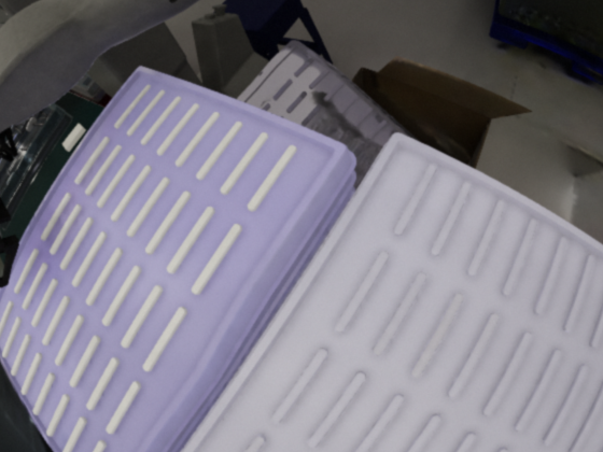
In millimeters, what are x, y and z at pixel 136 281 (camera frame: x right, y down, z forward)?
(-183, 63, 334)

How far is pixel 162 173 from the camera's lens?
37.2cm

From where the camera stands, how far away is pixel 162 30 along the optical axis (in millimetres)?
556

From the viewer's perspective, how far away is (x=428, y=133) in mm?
947

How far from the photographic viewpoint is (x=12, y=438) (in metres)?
0.38

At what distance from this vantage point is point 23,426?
387 mm

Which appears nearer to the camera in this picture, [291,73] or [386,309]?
[386,309]

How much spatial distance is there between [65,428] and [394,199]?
1.581ft

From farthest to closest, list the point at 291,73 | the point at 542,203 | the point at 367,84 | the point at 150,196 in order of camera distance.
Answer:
the point at 542,203 → the point at 367,84 → the point at 291,73 → the point at 150,196

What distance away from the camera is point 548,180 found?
1.06 m

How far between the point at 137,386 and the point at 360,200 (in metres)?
0.29

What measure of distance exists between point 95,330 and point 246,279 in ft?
0.67

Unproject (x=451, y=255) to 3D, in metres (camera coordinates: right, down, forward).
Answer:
(0.136, 0.028, 0.279)

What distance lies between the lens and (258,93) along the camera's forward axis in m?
0.77

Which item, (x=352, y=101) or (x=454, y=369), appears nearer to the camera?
(x=454, y=369)

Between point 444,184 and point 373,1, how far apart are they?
1778 millimetres

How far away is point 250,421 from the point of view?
266mm
